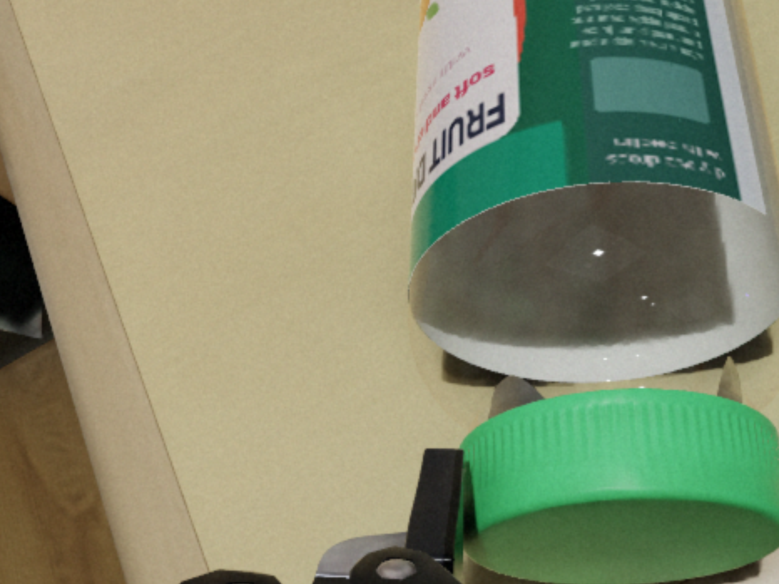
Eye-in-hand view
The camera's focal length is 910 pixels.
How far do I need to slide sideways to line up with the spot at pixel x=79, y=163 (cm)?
Something like 17.7 cm left.
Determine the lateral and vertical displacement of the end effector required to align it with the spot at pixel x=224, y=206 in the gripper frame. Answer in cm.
Move 12.0 cm left and 3.2 cm up.
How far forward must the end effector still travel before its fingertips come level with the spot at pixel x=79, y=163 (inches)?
5.6 in more.
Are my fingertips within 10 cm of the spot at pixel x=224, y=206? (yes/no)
no
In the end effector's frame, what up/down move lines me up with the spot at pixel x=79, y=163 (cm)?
It's 4.2 cm up in the gripper's frame.
